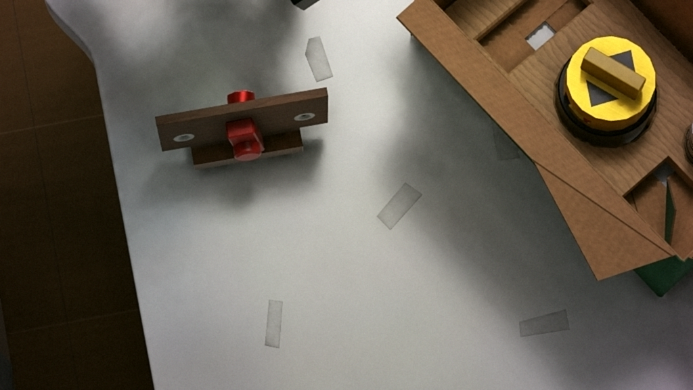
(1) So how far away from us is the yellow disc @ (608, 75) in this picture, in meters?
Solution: 1.40
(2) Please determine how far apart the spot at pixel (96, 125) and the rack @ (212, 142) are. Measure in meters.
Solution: 0.83
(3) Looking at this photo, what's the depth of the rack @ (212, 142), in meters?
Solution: 1.44
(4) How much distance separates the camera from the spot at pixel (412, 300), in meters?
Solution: 1.44
